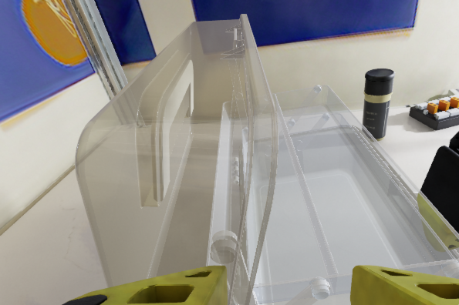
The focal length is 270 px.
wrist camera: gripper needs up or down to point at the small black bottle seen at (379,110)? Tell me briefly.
Go up to aim at the small black bottle seen at (379,110).
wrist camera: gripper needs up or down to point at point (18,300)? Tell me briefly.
Go down to aim at point (18,300).
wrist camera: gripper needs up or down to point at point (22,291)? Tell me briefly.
Go down to aim at point (22,291).
